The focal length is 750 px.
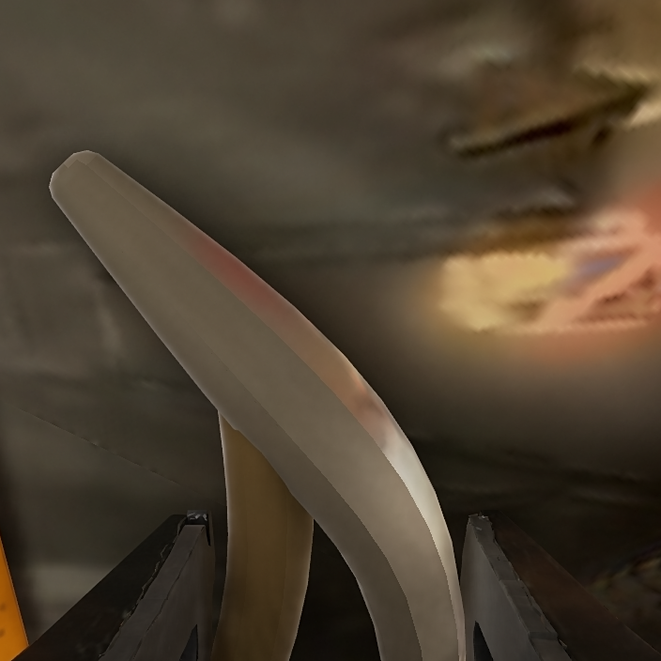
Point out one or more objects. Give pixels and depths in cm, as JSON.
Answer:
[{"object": "olive-brown pliers", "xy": [207, 299], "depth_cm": 6.9}]

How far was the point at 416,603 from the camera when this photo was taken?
8.3 centimetres

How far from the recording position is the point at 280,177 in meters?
0.083

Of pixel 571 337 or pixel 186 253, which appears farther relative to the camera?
pixel 571 337

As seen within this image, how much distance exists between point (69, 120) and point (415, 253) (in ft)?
0.134

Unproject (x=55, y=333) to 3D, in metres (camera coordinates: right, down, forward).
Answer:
(-0.034, 0.000, 0.092)

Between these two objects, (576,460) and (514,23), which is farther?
(576,460)

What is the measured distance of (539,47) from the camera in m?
0.077

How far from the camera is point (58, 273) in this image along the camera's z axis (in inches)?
3.46

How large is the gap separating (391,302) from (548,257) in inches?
0.75

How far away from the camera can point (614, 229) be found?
0.086 m

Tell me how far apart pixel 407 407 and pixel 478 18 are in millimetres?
47

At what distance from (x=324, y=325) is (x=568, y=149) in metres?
0.034

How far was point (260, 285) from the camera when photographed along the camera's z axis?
0.240ft

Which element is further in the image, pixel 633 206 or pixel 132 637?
pixel 633 206

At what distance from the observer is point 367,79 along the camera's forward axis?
0.256 ft

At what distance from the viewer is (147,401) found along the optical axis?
97 millimetres

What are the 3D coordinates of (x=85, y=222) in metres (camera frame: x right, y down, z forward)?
(-0.022, -0.010, 0.067)
